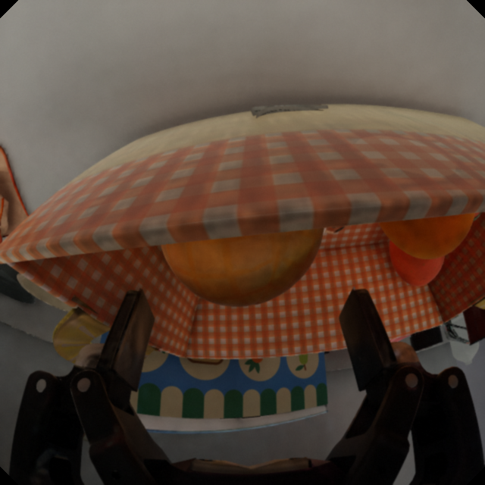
Query: Which direction and how far sideways to align the fingertips with the spot at (29,141), in m? Tell me briefly.
Result: Close to 0.162 m to the left.
Query: side-to-side offset of the spot at (405,58) from fingertips
(Unit: m) Tell me briefly.
Result: 0.087 m to the right to line up with the spot at (405,58).
Query: How far are the gripper fingertips from the spot at (341,240), in m? Tell me briefly.
Result: The gap is 0.132 m.
Query: What is the depth gap between the gripper fingertips and the spot at (29,141), along the approach direction only, in m? Tell me briefly.
Result: Looks like 0.060 m.
